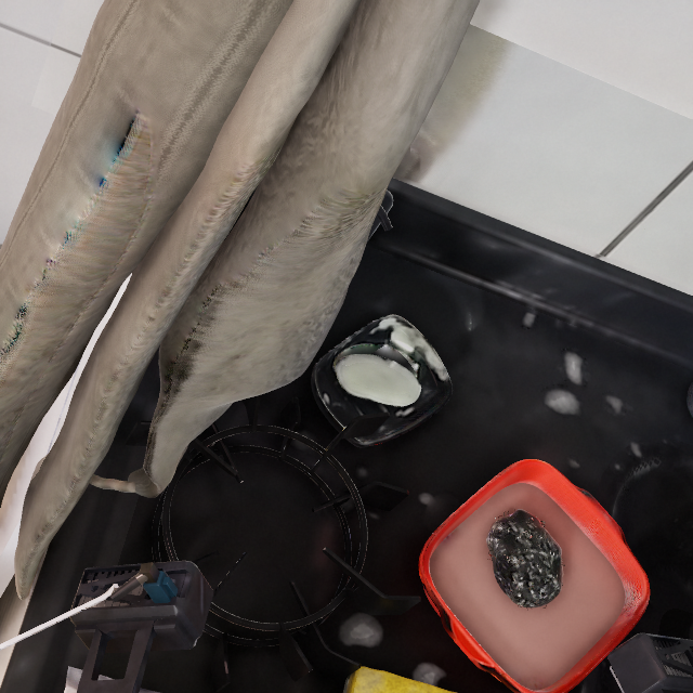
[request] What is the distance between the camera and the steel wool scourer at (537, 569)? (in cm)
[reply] Somewhere near 116.0 cm.
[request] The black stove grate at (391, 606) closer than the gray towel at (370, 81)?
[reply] nope
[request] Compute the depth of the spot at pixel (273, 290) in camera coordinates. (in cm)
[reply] 71.8 cm from the camera.
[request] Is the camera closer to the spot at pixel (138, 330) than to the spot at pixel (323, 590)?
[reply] yep
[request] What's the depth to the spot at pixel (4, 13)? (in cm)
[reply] Its depth is about 116.4 cm.
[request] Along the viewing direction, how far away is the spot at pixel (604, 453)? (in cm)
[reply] Roughly 126.6 cm.
